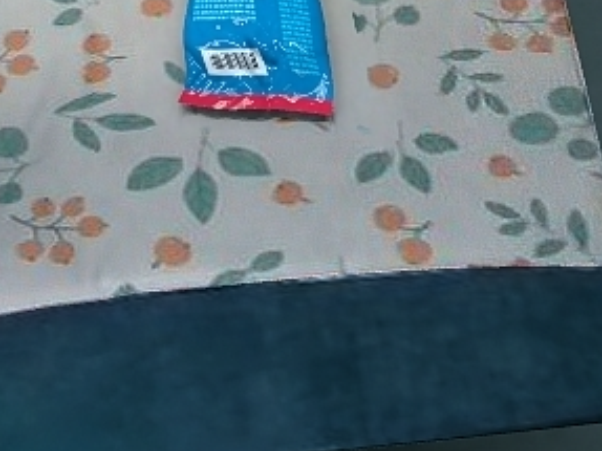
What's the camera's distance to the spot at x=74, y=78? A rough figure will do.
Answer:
1.3 m.
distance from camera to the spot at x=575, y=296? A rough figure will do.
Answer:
1.1 m.
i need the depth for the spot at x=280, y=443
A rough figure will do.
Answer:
1.1 m.
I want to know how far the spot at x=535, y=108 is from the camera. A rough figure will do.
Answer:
1.2 m.
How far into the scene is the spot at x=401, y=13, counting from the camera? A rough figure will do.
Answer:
1.3 m.
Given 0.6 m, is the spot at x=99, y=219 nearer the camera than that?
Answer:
No.
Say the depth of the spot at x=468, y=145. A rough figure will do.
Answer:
1.2 m.
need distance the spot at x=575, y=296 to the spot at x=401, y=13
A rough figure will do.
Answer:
0.3 m.
